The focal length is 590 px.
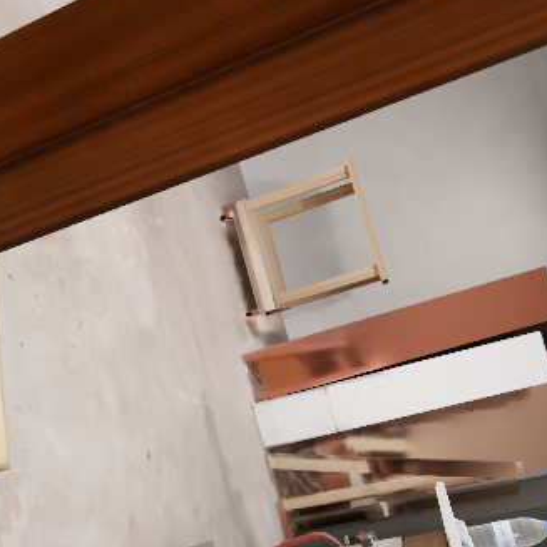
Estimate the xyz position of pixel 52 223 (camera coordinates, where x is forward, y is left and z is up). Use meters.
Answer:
(0.201, 0.077, 0.016)

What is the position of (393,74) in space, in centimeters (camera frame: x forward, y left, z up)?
(17.4, -3.2, 5.4)

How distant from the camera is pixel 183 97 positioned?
16.1 centimetres

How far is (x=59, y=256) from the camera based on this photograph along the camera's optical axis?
172.7cm

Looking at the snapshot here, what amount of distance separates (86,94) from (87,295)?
5.726 ft

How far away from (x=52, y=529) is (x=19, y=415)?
0.277 meters

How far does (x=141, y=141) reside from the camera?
0.173 metres

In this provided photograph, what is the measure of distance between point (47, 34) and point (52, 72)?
1.4 centimetres

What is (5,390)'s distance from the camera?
4.250 feet

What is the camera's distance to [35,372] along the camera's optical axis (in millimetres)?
1428

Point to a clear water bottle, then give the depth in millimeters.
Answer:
(529,534), 1294 millimeters

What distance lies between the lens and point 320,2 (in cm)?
15.3

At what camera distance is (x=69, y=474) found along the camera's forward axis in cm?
141.8

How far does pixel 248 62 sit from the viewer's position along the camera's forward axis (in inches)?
6.10
